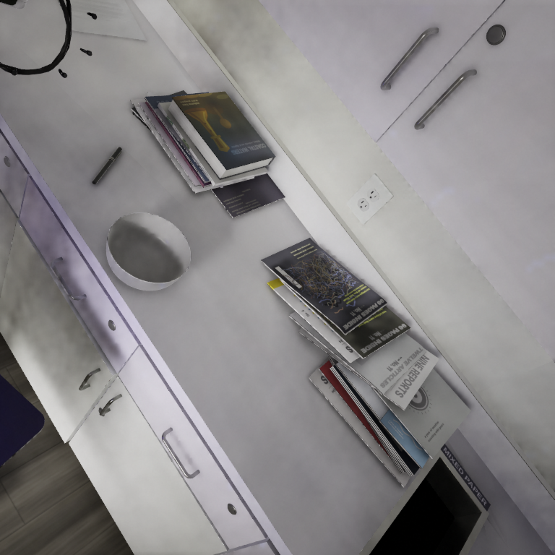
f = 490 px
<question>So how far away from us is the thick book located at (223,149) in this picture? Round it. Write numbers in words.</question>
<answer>one hundred twenty-three centimetres</answer>
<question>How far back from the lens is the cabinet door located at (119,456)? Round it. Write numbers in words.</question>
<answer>one hundred twenty-six centimetres</answer>
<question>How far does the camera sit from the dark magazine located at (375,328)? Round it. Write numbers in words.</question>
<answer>one hundred seventeen centimetres</answer>
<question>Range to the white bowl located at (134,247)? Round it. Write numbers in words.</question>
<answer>one hundred four centimetres</answer>
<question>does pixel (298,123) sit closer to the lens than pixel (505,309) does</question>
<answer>nope</answer>
